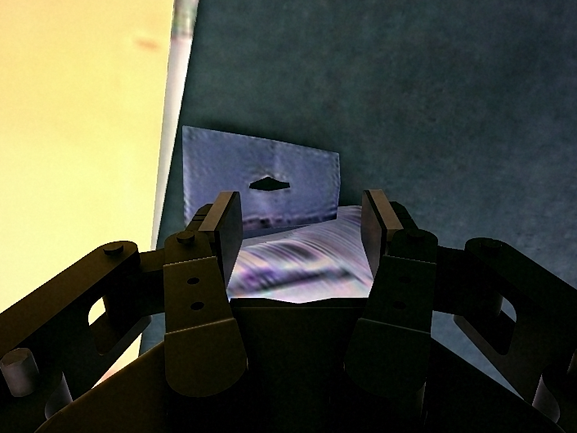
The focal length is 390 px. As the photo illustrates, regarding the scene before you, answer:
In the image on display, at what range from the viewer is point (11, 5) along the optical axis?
0.597 feet

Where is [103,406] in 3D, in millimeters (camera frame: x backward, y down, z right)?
(-63, 30, -29)

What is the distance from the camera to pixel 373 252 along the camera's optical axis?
130mm

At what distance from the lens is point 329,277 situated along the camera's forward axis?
16.7cm

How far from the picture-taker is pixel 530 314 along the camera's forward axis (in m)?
0.083

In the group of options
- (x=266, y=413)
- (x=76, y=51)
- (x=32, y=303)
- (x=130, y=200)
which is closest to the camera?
(x=266, y=413)

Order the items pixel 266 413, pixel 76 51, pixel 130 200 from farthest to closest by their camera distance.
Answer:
pixel 130 200, pixel 76 51, pixel 266 413

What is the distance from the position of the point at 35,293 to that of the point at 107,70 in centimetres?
14.2

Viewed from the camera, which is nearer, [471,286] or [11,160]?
[471,286]

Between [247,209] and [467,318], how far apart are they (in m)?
0.123

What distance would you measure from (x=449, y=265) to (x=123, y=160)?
6.97 inches

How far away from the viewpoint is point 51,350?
0.272 feet

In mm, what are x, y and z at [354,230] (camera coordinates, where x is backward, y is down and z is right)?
(-205, 7, 35)

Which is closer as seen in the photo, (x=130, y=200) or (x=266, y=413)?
(x=266, y=413)

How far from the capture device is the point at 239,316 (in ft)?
0.269

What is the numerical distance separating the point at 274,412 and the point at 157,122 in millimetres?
179

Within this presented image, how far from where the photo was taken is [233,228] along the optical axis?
140mm

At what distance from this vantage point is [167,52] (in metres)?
0.194

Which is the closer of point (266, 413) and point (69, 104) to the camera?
point (266, 413)

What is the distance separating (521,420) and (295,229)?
0.155 m

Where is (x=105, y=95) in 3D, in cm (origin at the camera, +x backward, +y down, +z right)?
(-20.0, -6.2, -9.3)

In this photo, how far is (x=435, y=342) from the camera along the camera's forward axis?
0.244 feet

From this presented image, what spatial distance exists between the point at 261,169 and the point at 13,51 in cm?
13.1
